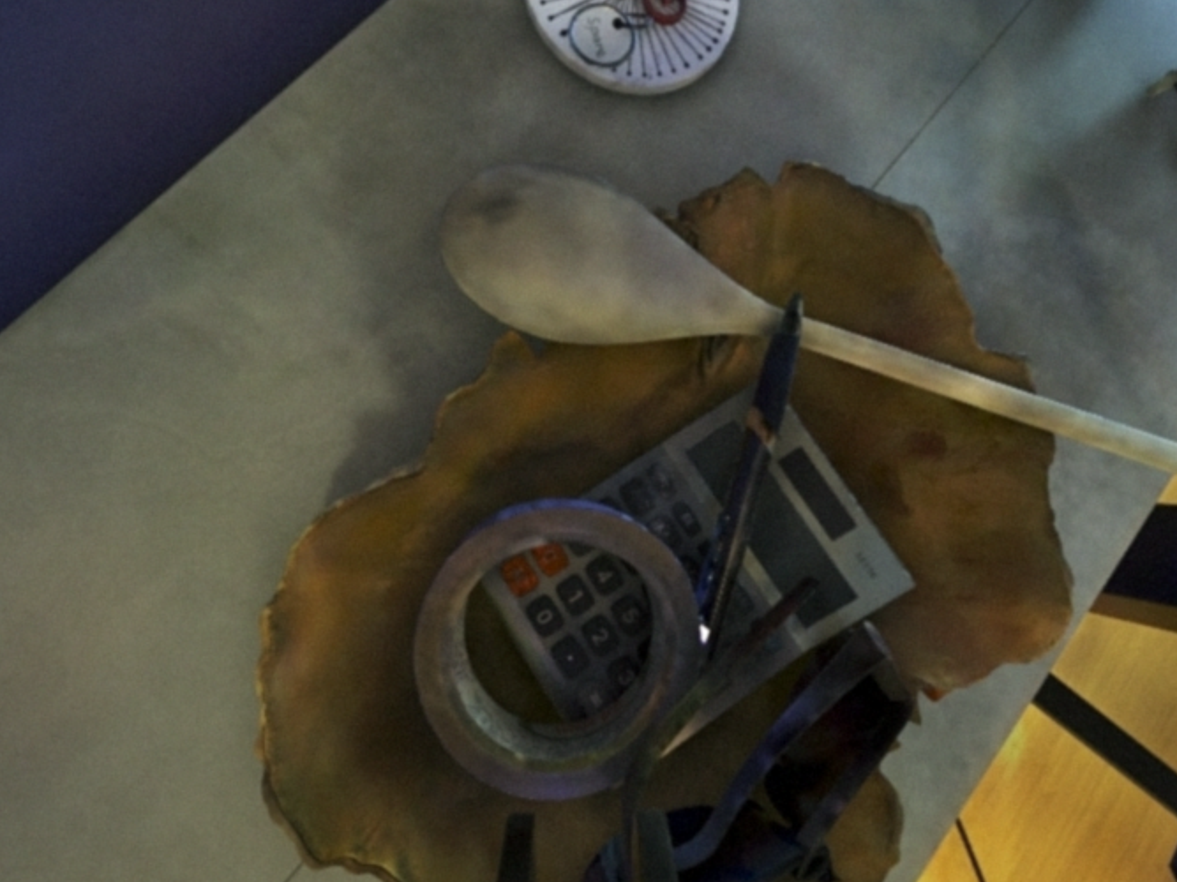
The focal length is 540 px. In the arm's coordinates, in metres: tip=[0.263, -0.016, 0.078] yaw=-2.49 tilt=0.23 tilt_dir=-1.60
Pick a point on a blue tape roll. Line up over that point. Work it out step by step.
Blue tape roll: pixel (590, 748)
Where the gripper would land: (545, 691)
Offset right in the image ≈ 0.013 m
Offset up in the image ≈ -0.008 m
Image right, in the arm's axes = (cos(yaw), sin(yaw)) = (cos(-2.49), sin(-2.49)) = (-0.795, -0.606)
Image up, in the arm's axes = (-sin(yaw), cos(yaw)) = (0.606, -0.795)
Move = offset right × image right + offset up × image up = 0.013 × (-0.795, -0.606) + (-0.008) × (0.606, -0.795) = (-0.015, -0.002) m
New position = tip + move = (0.263, -0.016) + (-0.015, -0.002) = (0.248, -0.018) m
Distance to move = √((-0.015)² + (-0.002)²) = 0.015 m
Lined up before moving (within 0.02 m)? 0.015 < 0.02, so yes
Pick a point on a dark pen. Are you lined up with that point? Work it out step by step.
Dark pen: pixel (726, 565)
Where the gripper would land: (545, 691)
Offset right in the image ≈ 0.060 m
Offset up in the image ≈ 0.051 m
Image right, in the arm's axes = (cos(yaw), sin(yaw)) = (cos(-2.49), sin(-2.49)) = (-0.795, -0.606)
Image up, in the arm's axes = (-sin(yaw), cos(yaw)) = (0.606, -0.795)
Move = offset right × image right + offset up × image up = 0.060 × (-0.795, -0.606) + 0.051 × (0.606, -0.795) = (-0.017, -0.077) m
New position = tip + move = (0.263, -0.016) + (-0.017, -0.077) = (0.246, -0.093) m
Distance to move = √((-0.017)² + (-0.077)²) = 0.079 m
Lined up (within 0.02 m)? 0.079 ≥ 0.02, so no
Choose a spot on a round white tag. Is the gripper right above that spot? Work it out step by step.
Round white tag: pixel (609, 29)
Where the gripper would land: (545, 691)
Offset right in the image ≈ 0.028 m
Offset up in the image ≈ 0.286 m
Image right, in the arm's axes = (cos(yaw), sin(yaw)) = (cos(-2.49), sin(-2.49)) = (-0.795, -0.606)
Image up, in the arm's axes = (-sin(yaw), cos(yaw)) = (0.606, -0.795)
Move = offset right × image right + offset up × image up = 0.028 × (-0.795, -0.606) + 0.286 × (0.606, -0.795) = (0.151, -0.244) m
New position = tip + move = (0.263, -0.016) + (0.151, -0.244) = (0.414, -0.260) m
Distance to move = √(0.151² + (-0.244)²) = 0.287 m
Lined up (within 0.02 m)? 0.287 ≥ 0.02, so no
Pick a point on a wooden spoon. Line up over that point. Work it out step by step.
Wooden spoon: pixel (528, 247)
Where the gripper would land: (545, 691)
Offset right in the image ≈ -0.011 m
Offset up in the image ≈ 0.163 m
Image right, in the arm's axes = (cos(yaw), sin(yaw)) = (cos(-2.49), sin(-2.49)) = (-0.795, -0.606)
Image up, in the arm's axes = (-sin(yaw), cos(yaw)) = (0.606, -0.795)
Move = offset right × image right + offset up × image up = -0.011 × (-0.795, -0.606) + 0.163 × (0.606, -0.795) = (0.108, -0.123) m
New position = tip + move = (0.263, -0.016) + (0.108, -0.123) = (0.371, -0.139) m
Distance to move = √(0.108² + (-0.123)²) = 0.164 m
Lined up before moving (within 0.02 m)? 0.164 ≥ 0.02, so no
